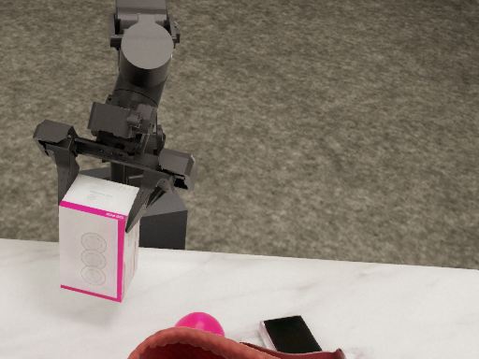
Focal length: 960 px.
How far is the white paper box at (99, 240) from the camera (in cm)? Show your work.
Real size ≈ 14.3 cm
Edge pixels: (99, 178), (99, 297)
Apparent size = 297 - 178 = 119 px
Depth = focal length × real size / apparent size = 960 × 14.3 / 119 = 115.4 cm
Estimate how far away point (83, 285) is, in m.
1.136
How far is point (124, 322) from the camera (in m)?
1.193
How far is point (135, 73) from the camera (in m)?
1.055
